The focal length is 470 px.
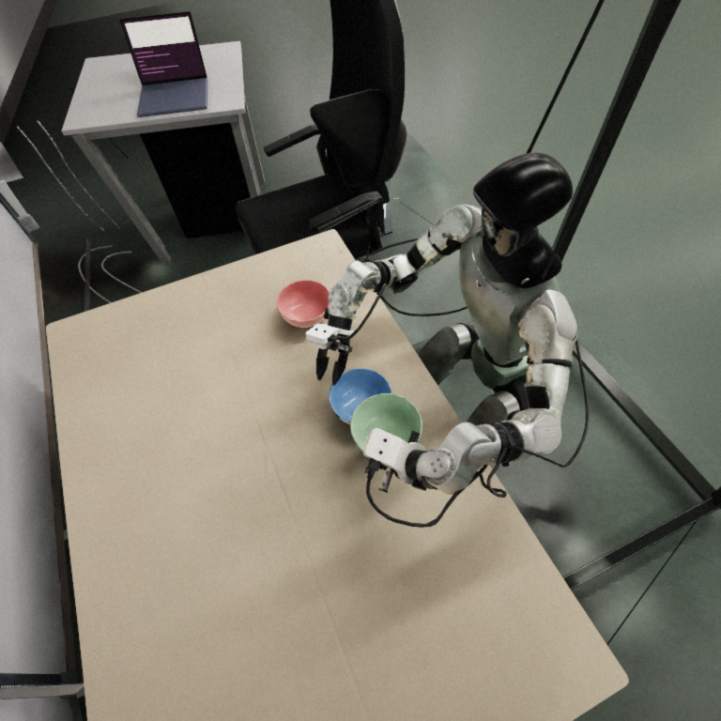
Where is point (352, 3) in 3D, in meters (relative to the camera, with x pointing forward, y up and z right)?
(1.496, 1.148, -0.026)

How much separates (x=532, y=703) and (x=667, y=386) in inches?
62.63

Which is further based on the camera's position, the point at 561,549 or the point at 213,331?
the point at 561,549

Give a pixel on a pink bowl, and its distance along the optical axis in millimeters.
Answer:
(305, 310), 1180 millimeters

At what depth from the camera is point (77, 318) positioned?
3.920 feet

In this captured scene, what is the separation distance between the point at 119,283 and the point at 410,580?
2116 millimetres

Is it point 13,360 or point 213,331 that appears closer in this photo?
point 213,331

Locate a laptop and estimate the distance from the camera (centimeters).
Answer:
(163, 47), 185.8 centimeters

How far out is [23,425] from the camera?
1.19 meters

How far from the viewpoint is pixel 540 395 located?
76.5 centimetres

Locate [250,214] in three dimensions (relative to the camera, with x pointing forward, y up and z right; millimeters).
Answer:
(1904, 597, -451)

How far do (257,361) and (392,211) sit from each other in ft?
5.64

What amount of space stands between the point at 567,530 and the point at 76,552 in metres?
1.46

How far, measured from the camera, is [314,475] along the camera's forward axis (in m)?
0.94

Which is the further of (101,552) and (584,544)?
(584,544)

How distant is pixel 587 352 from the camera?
72.86 inches

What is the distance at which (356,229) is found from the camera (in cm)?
183.3

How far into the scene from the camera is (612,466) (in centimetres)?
172.6

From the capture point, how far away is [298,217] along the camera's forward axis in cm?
188.5
